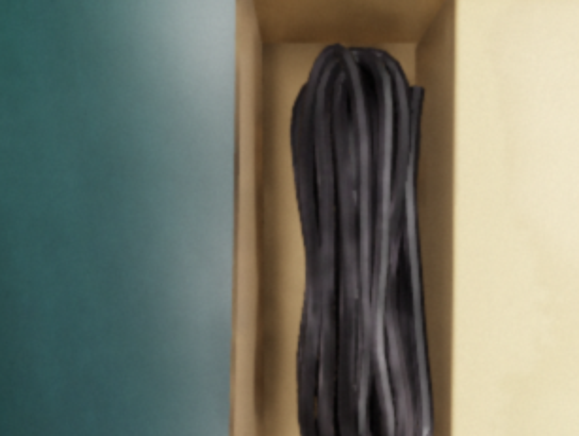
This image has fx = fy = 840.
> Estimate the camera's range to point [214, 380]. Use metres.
0.241 m
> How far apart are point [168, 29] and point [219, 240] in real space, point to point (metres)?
0.061 m
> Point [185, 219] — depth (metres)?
0.242 m
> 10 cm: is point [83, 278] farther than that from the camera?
yes
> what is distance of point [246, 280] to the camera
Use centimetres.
18.6 cm
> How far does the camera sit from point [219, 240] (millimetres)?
242 mm
